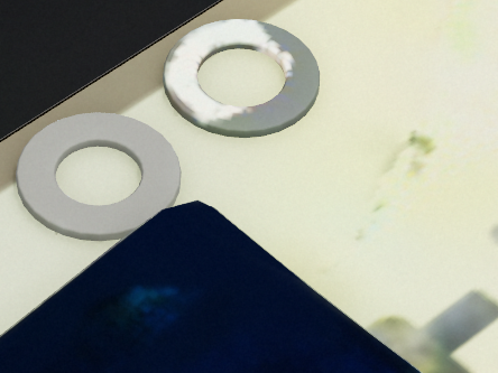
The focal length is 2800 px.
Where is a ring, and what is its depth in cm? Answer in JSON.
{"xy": [286, 101], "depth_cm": 101.3}
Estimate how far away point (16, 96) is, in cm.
205.4
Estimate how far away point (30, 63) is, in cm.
207.7
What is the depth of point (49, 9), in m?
2.117
